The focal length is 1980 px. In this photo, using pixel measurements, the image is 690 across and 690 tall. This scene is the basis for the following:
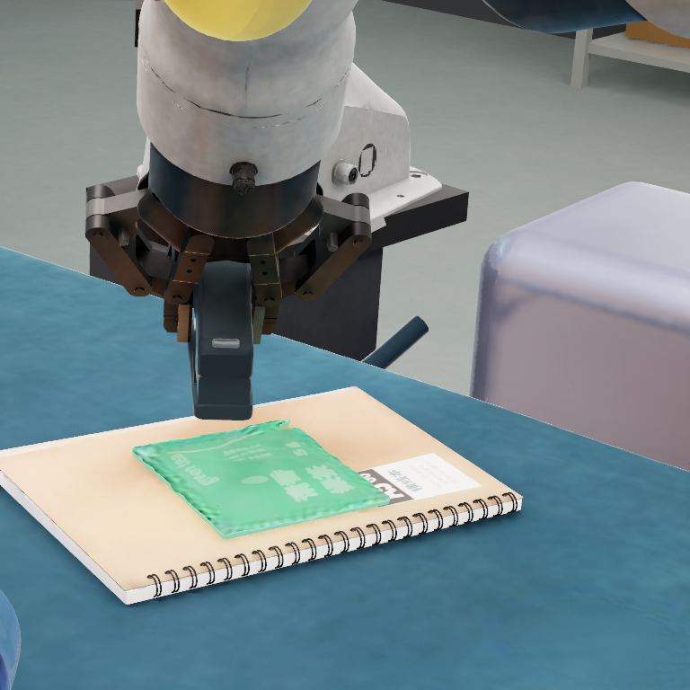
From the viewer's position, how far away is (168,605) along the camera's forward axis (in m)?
0.84

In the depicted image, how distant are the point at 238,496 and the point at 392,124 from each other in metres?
0.48

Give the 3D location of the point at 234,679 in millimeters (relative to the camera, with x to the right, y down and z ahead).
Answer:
(-44, 134, 791)

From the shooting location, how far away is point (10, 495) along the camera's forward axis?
93.4 cm

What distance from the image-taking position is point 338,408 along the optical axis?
1.04 metres

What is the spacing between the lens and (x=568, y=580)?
88.8 centimetres

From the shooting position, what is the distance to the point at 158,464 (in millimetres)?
950

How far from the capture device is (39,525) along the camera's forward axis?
0.91m

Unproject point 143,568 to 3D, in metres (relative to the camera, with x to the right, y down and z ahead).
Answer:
(-0.088, 0.097, 0.859)

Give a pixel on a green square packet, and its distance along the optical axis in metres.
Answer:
[263,482], 0.935 metres

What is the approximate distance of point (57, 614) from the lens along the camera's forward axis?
831 mm

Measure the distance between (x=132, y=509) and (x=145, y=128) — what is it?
187 mm

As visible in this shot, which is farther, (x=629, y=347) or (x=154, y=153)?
(x=629, y=347)

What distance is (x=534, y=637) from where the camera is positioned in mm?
838

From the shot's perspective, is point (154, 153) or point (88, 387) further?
point (88, 387)

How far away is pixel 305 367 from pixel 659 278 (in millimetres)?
242

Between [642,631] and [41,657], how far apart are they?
0.838ft
